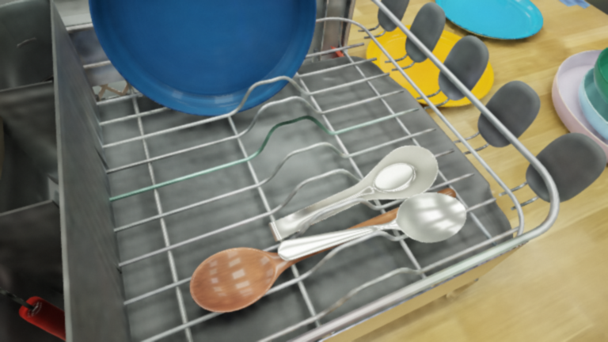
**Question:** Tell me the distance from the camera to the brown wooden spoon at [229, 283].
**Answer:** About 0.259m

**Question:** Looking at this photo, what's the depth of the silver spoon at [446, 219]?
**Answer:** About 0.298m

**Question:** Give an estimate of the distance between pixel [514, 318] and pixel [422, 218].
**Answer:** About 0.124m

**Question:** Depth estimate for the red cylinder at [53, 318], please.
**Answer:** About 0.196m

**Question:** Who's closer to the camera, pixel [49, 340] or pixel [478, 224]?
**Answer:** Pixel [49, 340]

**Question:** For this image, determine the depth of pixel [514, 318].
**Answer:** About 0.311m

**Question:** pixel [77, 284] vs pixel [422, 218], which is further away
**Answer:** Pixel [422, 218]

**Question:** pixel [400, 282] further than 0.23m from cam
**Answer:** Yes

